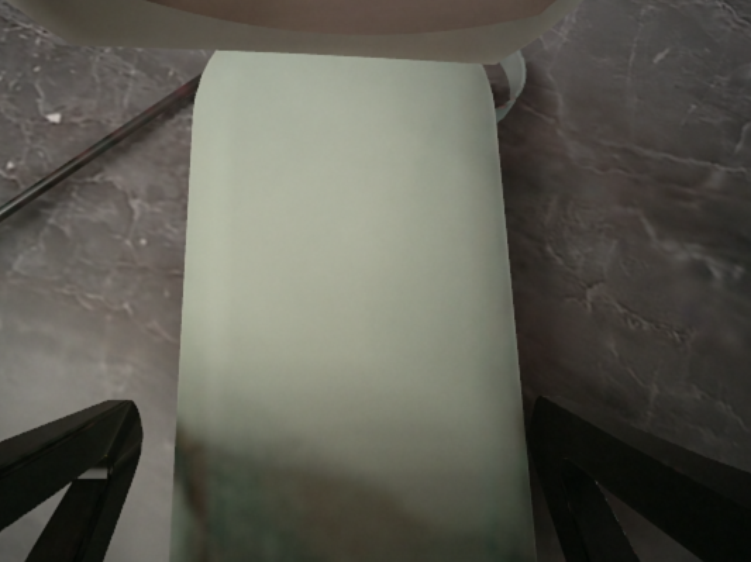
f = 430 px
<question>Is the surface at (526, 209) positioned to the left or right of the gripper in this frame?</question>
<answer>Right</answer>
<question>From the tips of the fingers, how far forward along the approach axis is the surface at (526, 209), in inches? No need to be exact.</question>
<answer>Approximately 2 inches</answer>
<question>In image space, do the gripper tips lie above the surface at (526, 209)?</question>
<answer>No</answer>
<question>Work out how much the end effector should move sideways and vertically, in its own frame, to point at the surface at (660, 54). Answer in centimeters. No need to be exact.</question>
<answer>Right: 11 centimeters, then up: 9 centimeters</answer>
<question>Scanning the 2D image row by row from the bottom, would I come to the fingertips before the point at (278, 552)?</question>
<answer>No</answer>
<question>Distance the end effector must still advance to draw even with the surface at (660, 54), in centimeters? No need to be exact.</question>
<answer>Approximately 8 centimeters</answer>
